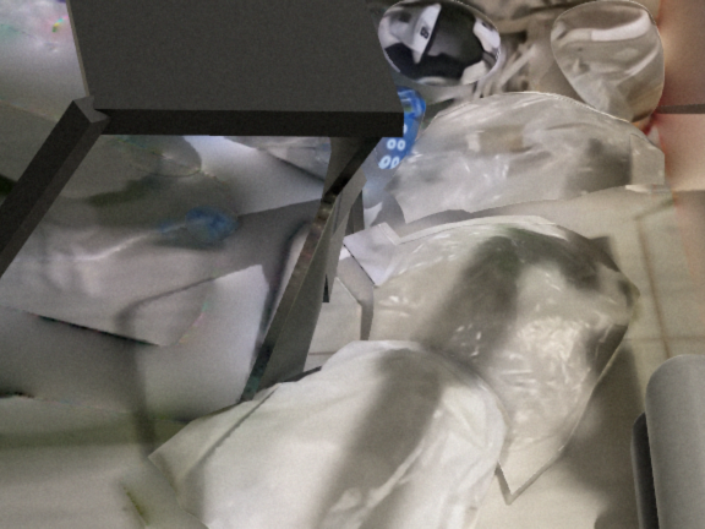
Is the crumpled plastic bag at (561, 146) nearer to the camera than the black stool at (163, 63), or the other way round? Answer: the black stool
Let me know the depth of the clear plastic bag at (481, 281). Answer: 2.85 m
How far do you reckon the point at (643, 170) is from the clear plastic bag at (481, 281)? Answer: 0.27 m
Is the point at (419, 307) less than 4.6 m out from the lens? Answer: yes
please estimate depth for the point at (643, 170) Answer: 3.01 m
Let me know the depth of the point at (291, 401). Answer: 2.76 m
